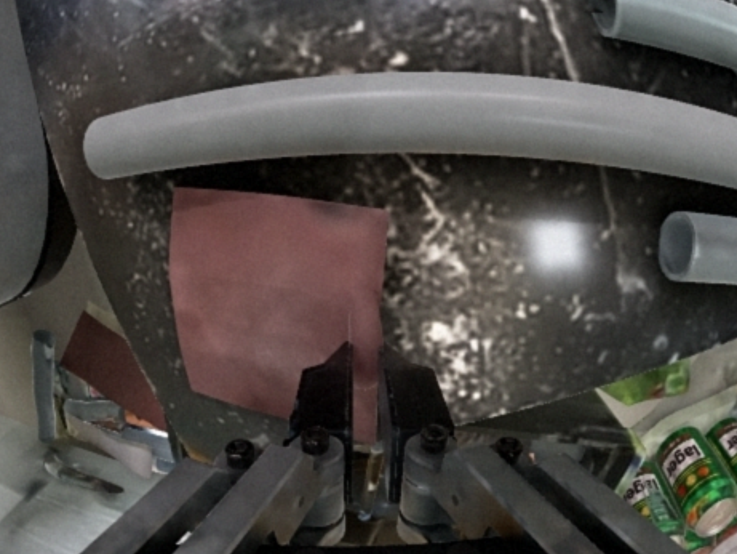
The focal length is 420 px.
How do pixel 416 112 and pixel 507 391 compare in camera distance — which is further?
pixel 507 391

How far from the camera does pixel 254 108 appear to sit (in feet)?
0.410

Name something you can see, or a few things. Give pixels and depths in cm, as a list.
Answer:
- red sheet (232, 282): 15.9 cm
- long gray pipe (376, 100): 12.0 cm

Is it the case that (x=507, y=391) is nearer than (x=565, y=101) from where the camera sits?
No

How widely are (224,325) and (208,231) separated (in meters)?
0.040

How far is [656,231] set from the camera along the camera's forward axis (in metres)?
0.142

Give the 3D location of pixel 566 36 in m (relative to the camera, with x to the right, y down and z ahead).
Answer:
(0.073, -0.089, 0.127)

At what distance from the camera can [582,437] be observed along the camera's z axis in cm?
25.4

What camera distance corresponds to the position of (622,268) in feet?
0.486

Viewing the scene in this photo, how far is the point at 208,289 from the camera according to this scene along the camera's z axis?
163 millimetres

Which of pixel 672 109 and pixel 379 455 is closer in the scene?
pixel 672 109

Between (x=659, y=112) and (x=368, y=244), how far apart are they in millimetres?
108

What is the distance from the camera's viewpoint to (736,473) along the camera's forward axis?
0.285 metres

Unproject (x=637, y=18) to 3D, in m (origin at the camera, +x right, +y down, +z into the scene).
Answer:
(0.090, -0.088, 0.104)

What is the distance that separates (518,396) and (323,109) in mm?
136

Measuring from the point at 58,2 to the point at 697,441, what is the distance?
621 mm

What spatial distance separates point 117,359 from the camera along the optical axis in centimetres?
47.1

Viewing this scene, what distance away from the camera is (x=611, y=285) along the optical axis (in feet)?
0.495
